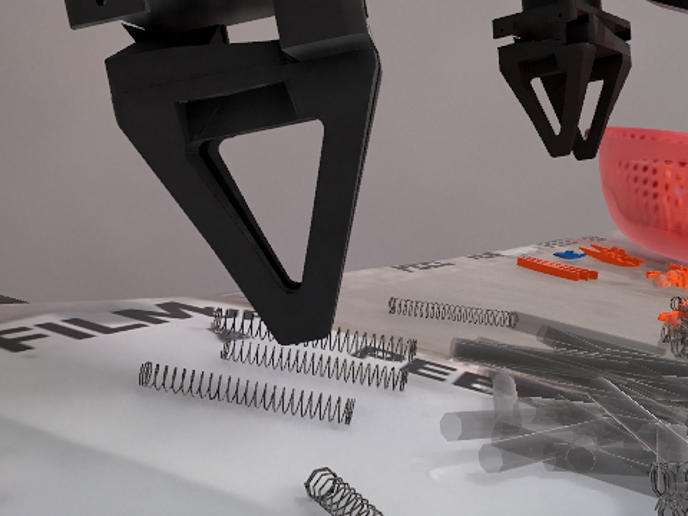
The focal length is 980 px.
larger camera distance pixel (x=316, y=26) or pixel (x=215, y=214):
Pixel (x=215, y=214)
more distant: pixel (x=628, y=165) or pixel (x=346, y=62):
Pixel (x=628, y=165)
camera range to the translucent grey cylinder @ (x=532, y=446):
9.4 inches
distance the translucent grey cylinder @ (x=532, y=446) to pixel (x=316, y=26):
4.4 inches
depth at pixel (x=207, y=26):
12.1 inches
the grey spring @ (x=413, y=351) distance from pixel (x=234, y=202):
2.6 inches
